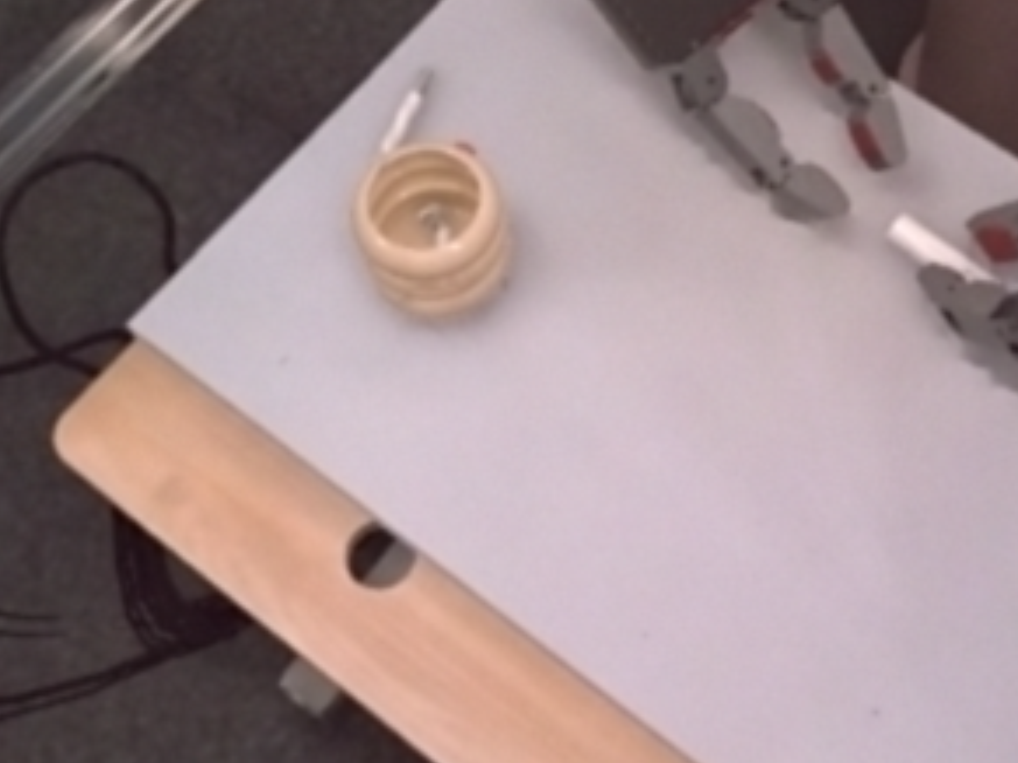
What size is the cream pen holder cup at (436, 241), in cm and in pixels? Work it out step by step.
Real span: about 12.4 cm
Opposite edges: (405, 147), (461, 314)
Apparent span = sqrt((461 - 405)^2 + (314 - 147)^2) = 176 px
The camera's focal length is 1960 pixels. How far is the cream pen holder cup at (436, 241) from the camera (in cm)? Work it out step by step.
Depth = focal length * real span / apparent span = 1960 * 12.4 / 176 = 138.1 cm
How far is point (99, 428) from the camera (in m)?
1.385
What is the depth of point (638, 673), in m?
1.281
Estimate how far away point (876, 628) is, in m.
1.296
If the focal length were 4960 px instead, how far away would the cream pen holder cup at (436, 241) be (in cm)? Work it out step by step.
Depth = focal length * real span / apparent span = 4960 * 12.4 / 176 = 349.5 cm
